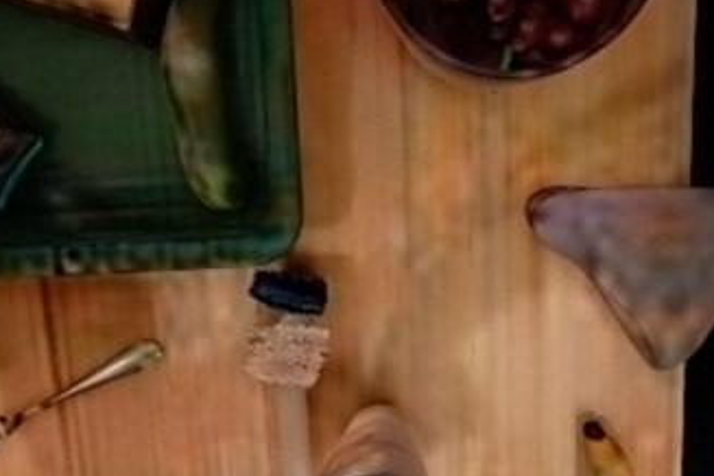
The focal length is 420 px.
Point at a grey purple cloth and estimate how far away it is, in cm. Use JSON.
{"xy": [704, 254], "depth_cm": 27.9}
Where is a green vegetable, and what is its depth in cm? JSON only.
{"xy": [215, 149], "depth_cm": 25.4}
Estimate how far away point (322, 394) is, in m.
0.305
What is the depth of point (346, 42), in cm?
27.9
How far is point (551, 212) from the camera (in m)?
0.279
